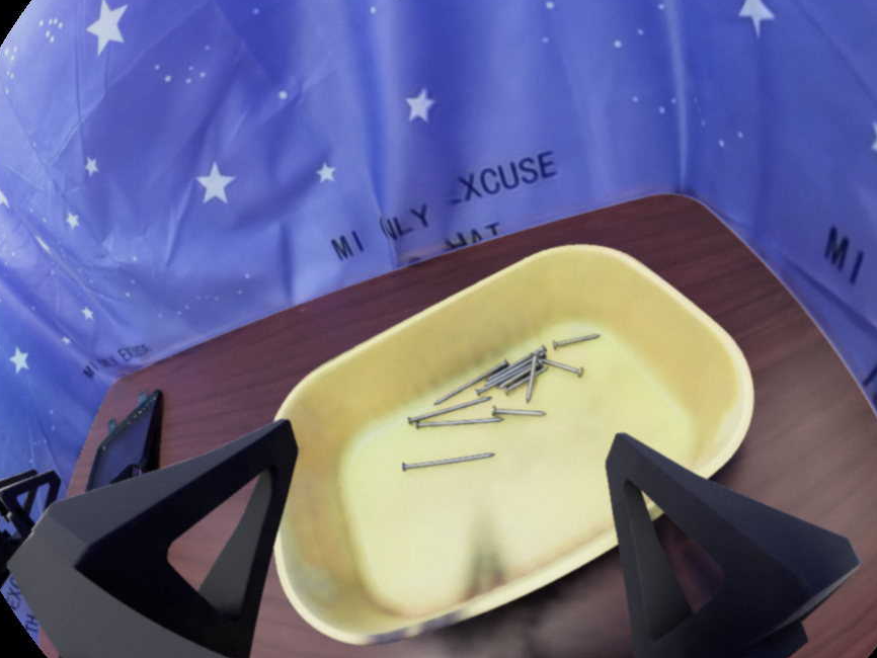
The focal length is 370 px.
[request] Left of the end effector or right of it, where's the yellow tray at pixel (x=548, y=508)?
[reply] right
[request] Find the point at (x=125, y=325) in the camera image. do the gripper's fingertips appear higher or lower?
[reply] lower
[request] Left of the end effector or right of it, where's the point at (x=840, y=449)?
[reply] right
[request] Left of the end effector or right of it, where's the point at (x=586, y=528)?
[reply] right
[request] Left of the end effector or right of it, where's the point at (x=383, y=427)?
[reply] left
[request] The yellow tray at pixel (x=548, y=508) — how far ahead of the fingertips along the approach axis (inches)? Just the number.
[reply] 1.7
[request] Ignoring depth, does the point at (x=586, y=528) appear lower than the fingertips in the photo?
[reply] yes
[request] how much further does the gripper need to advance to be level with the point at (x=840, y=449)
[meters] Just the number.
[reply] 0.009
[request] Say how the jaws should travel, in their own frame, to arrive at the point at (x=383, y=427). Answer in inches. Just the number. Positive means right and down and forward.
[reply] (-2.1, 3.9, 4.7)
